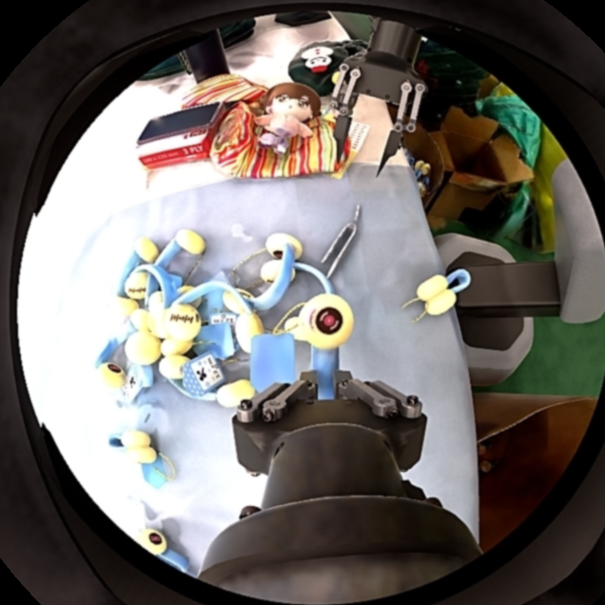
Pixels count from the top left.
> So which is further, the surface at (321, 300) or the open cardboard box at (464, 156)?
The open cardboard box at (464, 156)
> Which is closest to the camera between the yellow blue accessory at (336, 319) and the doll at (292, 115)?
The yellow blue accessory
> Where along the depth axis is the surface at (563, 465), counting from the camera? (in cm)
47.5 cm
> Distance of the surface at (539, 277) from the lens? (in cm)
51.4 cm
